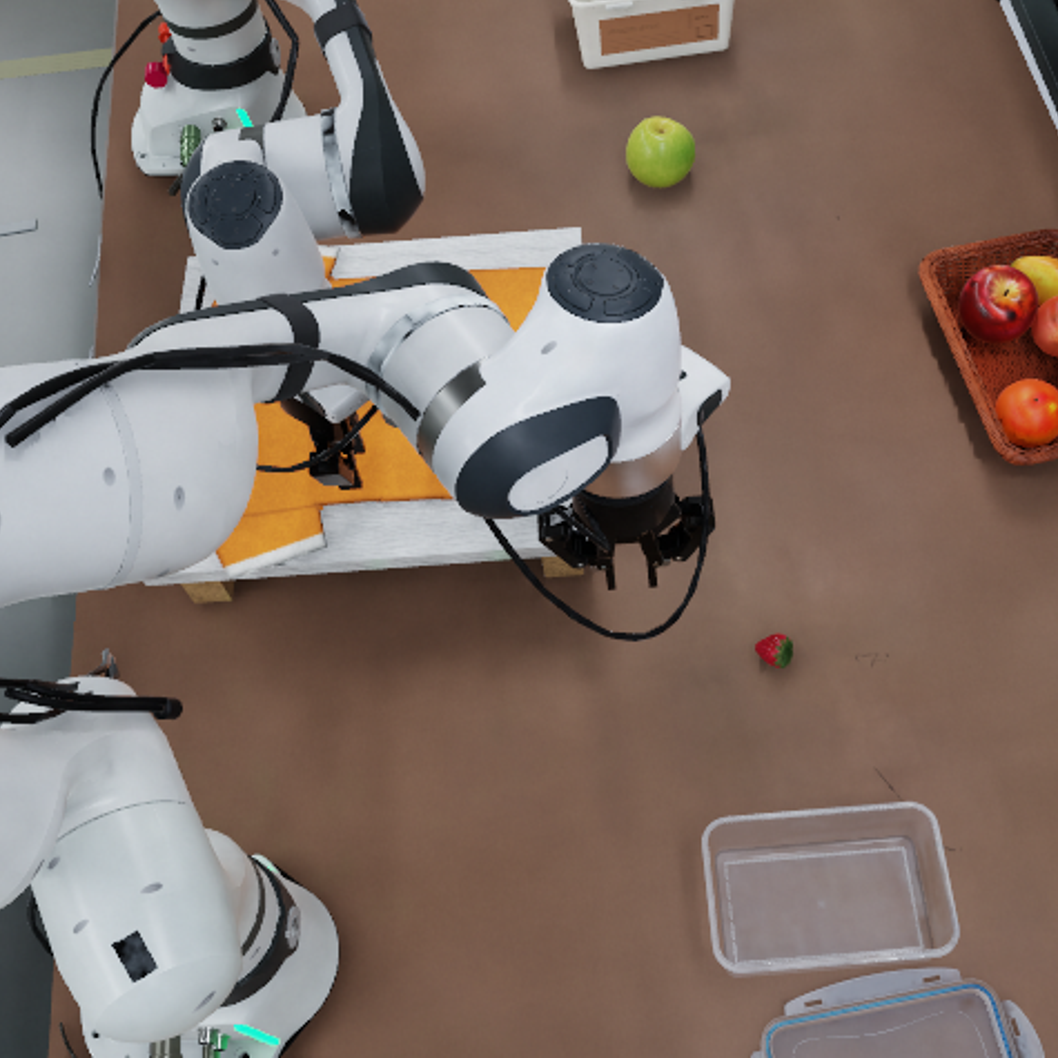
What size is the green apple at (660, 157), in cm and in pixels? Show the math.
True span ≈ 8.2 cm
Opposite edges: (660, 118), (660, 187)
Span in the image = 187 - 118 = 69 px
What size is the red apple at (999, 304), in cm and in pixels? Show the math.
True span ≈ 8.4 cm
Opposite edges: (958, 304), (1037, 304)
Span in the image = 1037 - 958 = 79 px
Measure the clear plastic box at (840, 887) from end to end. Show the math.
True span ≈ 20.6 cm
Opposite edges: (708, 899), (948, 879)
Span in the image = √((948 - 708)² + (899 - 879)²) = 241 px
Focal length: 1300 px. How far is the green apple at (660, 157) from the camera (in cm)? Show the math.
Distance from the camera = focal length × true span / span in the image = 1300 × 8.2 / 69 = 154.5 cm
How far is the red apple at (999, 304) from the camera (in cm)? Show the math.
Distance from the camera = focal length × true span / span in the image = 1300 × 8.4 / 79 = 138.2 cm
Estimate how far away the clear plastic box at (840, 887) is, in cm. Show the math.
Distance from the camera = focal length × true span / span in the image = 1300 × 20.6 / 241 = 111.1 cm
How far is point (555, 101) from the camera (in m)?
1.73
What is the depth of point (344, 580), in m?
1.37
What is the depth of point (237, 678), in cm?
131.5
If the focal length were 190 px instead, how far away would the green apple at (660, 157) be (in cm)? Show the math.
Distance from the camera = focal length × true span / span in the image = 190 × 8.2 / 69 = 22.6 cm
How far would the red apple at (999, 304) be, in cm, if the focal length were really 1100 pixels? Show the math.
Distance from the camera = focal length × true span / span in the image = 1100 × 8.4 / 79 = 117.0 cm
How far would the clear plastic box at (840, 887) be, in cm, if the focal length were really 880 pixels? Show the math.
Distance from the camera = focal length × true span / span in the image = 880 × 20.6 / 241 = 75.2 cm
